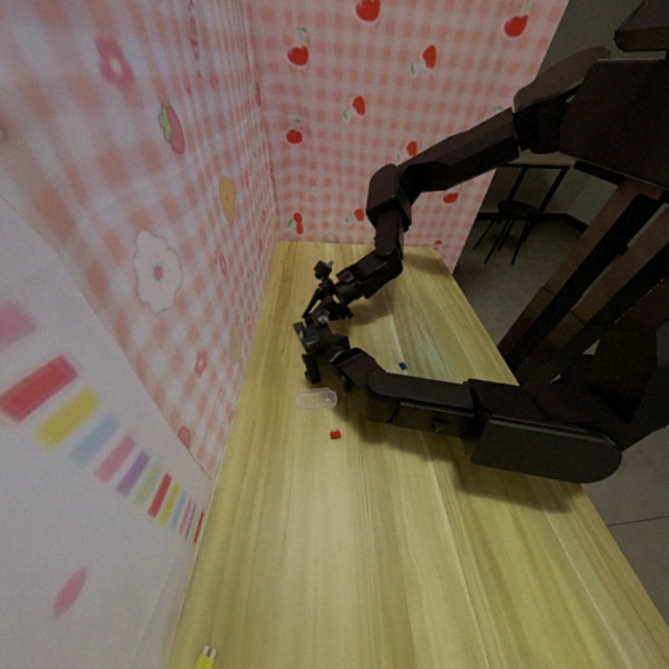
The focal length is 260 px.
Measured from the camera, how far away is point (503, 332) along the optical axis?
180.5 centimetres

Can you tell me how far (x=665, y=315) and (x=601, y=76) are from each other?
38.5 centimetres

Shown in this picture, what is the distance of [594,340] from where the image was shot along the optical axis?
597mm

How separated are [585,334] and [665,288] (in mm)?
328

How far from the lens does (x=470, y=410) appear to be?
36.5 centimetres

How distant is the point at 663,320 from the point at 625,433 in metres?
0.14

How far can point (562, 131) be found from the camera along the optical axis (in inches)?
18.02

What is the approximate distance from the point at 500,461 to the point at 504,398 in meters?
0.08

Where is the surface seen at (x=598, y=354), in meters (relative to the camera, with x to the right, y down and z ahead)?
(0.369, 0.029, 0.369)

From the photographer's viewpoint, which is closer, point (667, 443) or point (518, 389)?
point (518, 389)

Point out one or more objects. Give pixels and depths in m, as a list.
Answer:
- clear plastic case (305, 403): 0.509 m

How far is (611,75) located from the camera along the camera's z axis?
1.257 ft

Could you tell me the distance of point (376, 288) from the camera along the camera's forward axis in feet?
1.96

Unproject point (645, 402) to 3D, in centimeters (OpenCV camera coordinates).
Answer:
(36.1, 7.9, 30.6)

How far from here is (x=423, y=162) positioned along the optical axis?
2.089 feet

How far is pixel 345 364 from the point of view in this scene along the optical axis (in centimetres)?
43.4

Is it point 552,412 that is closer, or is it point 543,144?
point 552,412
